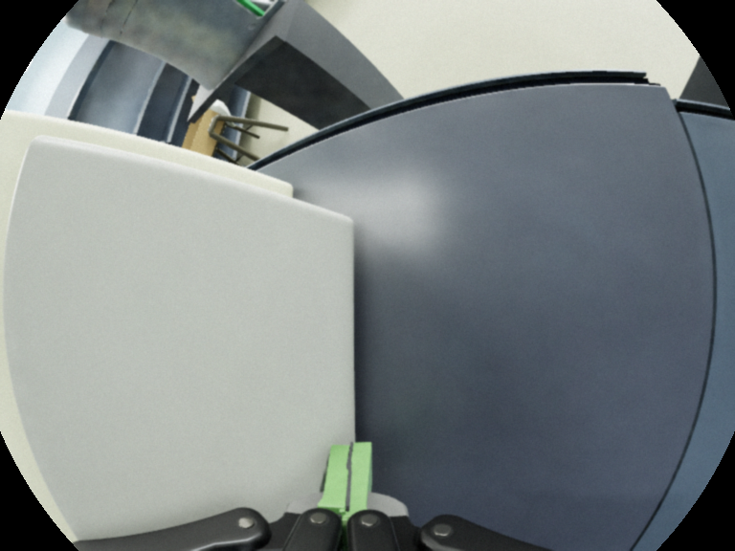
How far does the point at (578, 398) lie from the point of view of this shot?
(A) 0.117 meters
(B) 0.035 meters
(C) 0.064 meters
(C)
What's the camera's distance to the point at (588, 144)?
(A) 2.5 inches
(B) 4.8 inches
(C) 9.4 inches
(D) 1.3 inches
(A)
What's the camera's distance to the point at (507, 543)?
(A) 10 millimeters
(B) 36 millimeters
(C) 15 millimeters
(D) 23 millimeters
(B)
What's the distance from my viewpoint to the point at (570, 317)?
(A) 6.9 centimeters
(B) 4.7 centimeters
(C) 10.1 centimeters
(A)
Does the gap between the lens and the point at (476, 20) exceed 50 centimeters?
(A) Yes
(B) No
(A)
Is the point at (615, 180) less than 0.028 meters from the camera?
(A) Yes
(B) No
(B)
